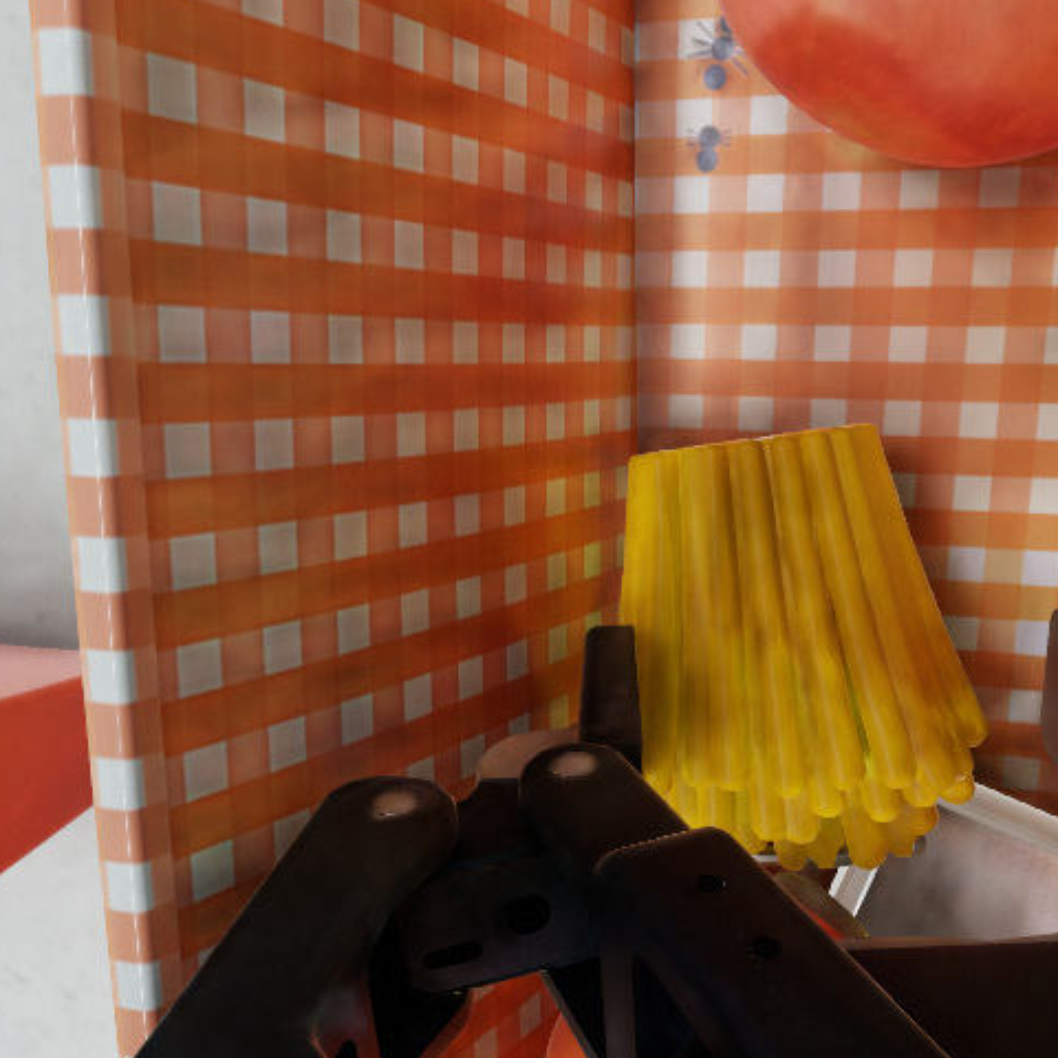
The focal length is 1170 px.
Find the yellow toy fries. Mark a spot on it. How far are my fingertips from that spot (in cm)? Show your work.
Where the fingertips would meet: at (833, 666), depth ≈ 17.0 cm
Yellow toy fries: at (858, 675), depth ≈ 15.3 cm
Forward = object depth - fingertip depth = 15.3 - 17.0 = -1.7 cm
Right of the fingertips ≈ -0.1 cm
Down from the fingertips ≈ 0.1 cm
Distance = √(forward² + right² + down²) = √((-1.7)² + (-0.1)² + 0.1²) = 1.7 cm
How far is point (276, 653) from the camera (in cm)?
12.3
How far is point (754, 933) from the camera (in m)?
0.088
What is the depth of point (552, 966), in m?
0.124
